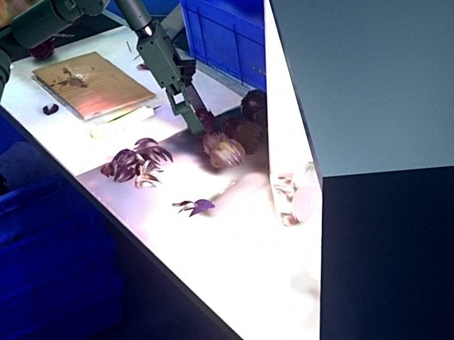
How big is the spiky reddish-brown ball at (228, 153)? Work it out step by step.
Real span ≈ 6.6 cm
Edge pixels: (210, 156), (244, 151)
Span in the image = √((244 - 210)² + (156 - 151)²) = 34 px
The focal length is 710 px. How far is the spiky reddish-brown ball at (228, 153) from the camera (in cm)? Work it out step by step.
Distance from the camera = focal length × real span / span in the image = 710 × 6.6 / 34 = 137.8 cm
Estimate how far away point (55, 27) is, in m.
1.289
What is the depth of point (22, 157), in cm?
208.5
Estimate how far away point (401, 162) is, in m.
0.635
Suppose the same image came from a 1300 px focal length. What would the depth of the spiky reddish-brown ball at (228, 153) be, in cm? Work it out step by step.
Distance from the camera = focal length × real span / span in the image = 1300 × 6.6 / 34 = 252.4 cm
